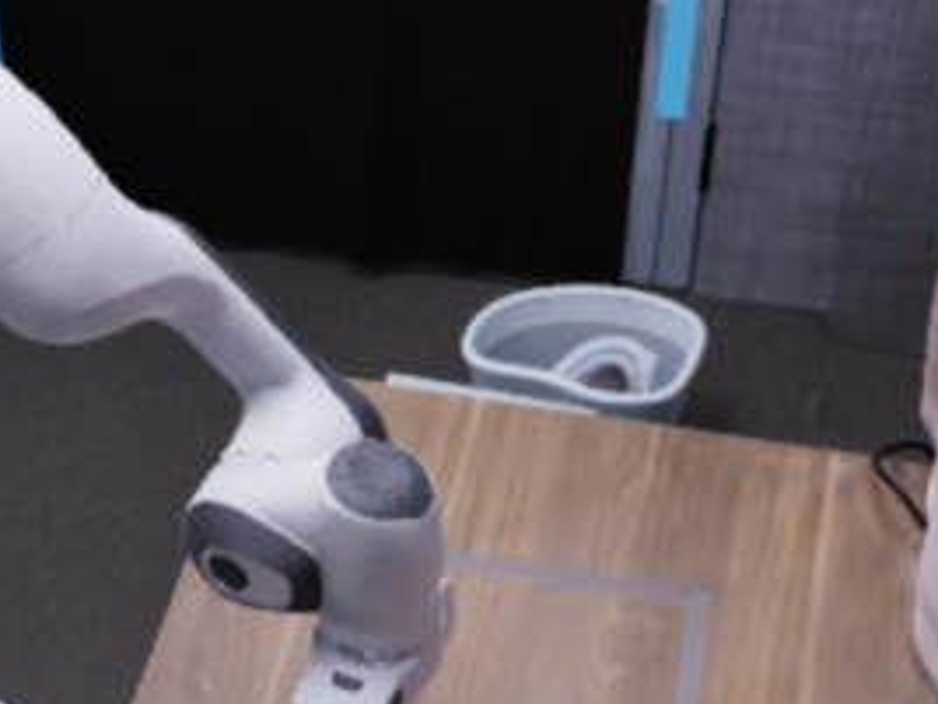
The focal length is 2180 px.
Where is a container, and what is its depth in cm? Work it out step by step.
Position in the image: (558, 355)
Opposite edges: (472, 320), (695, 370)
Span in the image = √((695 - 472)² + (370 - 320)²) = 229 px
Real span ≈ 31.9 cm
Distance from the camera = focal length × real span / span in the image = 2180 × 31.9 / 229 = 303.7 cm
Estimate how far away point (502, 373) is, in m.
2.970
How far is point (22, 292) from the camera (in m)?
1.346
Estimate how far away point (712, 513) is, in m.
2.019
